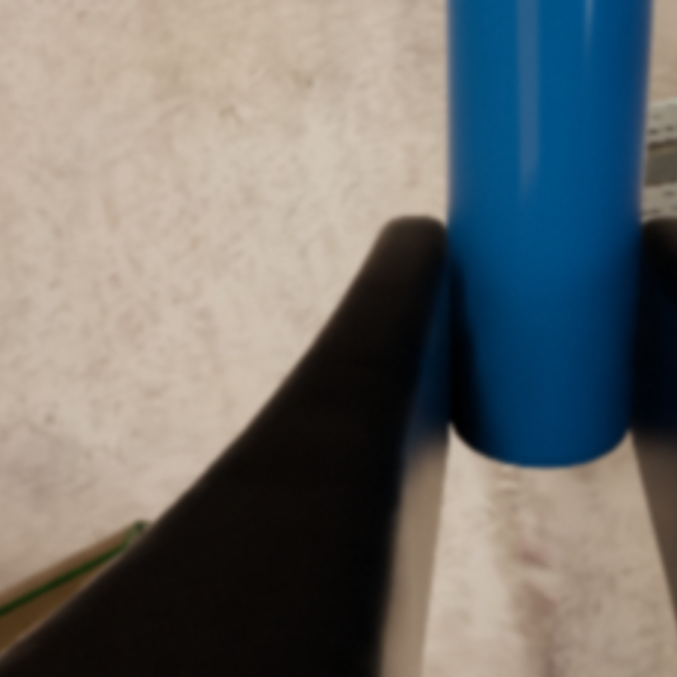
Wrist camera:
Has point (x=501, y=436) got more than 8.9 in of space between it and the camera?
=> No.
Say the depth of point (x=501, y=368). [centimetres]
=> 8.9 cm.
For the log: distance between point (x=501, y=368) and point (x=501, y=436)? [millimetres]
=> 7 mm.
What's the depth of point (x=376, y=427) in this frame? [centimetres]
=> 6.4 cm.
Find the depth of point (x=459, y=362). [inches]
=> 3.7 in.
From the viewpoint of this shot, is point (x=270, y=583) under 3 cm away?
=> No.
